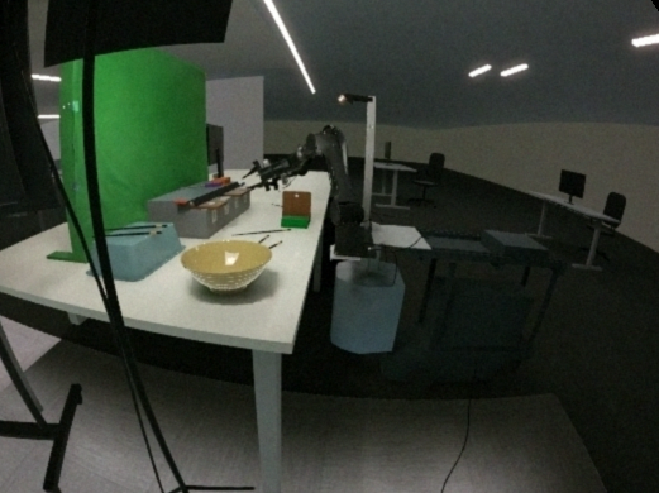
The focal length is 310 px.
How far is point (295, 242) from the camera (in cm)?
109.1
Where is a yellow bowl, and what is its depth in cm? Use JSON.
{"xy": [235, 266], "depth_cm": 81.2}
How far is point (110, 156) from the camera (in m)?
0.927
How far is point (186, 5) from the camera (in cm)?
28.6
